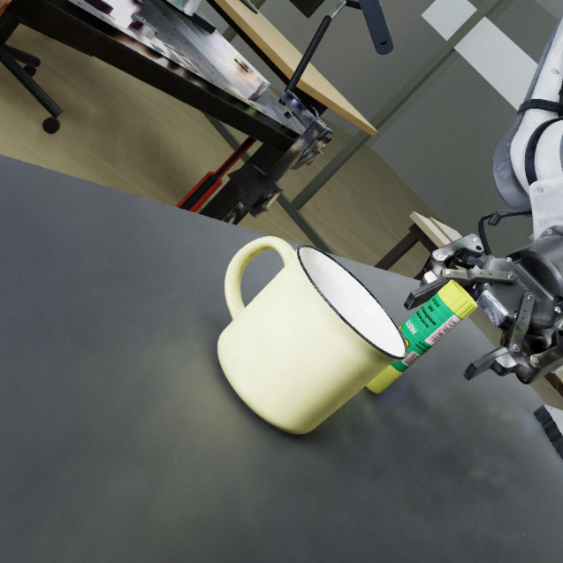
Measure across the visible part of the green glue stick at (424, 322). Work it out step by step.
Real size: about 2.9 cm
Opposite edges: (415, 312), (439, 340)
Size in the image = sqrt((439 - 415)^2 + (340 - 312)^2) = 37 px
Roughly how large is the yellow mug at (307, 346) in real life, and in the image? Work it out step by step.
Real size: about 12.4 cm
Opposite edges: (235, 253), (349, 400)
Size in the image = sqrt((349 - 235)^2 + (400 - 253)^2) = 186 px
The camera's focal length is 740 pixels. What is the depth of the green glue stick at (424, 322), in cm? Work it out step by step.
Depth = focal length * real size / size in the image = 740 * 2.9 / 37 = 58.0 cm
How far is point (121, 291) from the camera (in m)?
0.450
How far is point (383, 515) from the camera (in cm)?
47.4
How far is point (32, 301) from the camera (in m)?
0.376
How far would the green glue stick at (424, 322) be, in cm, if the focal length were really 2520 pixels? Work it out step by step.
Depth = focal length * real size / size in the image = 2520 * 2.9 / 37 = 197.5 cm
